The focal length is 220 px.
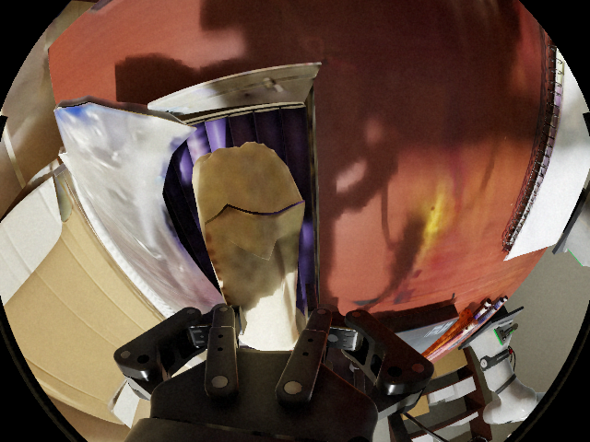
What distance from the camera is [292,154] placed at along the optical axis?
0.383ft

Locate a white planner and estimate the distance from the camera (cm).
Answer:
(526, 206), 16.1 cm

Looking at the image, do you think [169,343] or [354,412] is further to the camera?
[169,343]

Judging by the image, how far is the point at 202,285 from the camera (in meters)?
0.150

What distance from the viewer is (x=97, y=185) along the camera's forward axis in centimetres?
9.1

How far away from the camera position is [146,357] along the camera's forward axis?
0.065m

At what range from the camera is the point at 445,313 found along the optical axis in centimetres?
27.5

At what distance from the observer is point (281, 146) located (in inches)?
4.61

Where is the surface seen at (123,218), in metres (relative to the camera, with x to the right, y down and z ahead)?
(-0.104, -0.001, 0.103)

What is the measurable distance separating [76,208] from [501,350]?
107.3 centimetres

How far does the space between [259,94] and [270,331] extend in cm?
15.5

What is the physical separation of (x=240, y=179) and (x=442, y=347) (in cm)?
55.2

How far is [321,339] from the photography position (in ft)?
0.272

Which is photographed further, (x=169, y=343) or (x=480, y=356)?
(x=480, y=356)

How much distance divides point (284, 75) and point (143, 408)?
465 mm

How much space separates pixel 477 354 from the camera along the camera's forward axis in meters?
0.489

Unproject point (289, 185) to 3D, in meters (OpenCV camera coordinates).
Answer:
(-0.002, -0.013, 0.080)

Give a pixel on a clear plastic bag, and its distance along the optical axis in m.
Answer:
[117,163], 0.083 m

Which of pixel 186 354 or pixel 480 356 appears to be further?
pixel 480 356
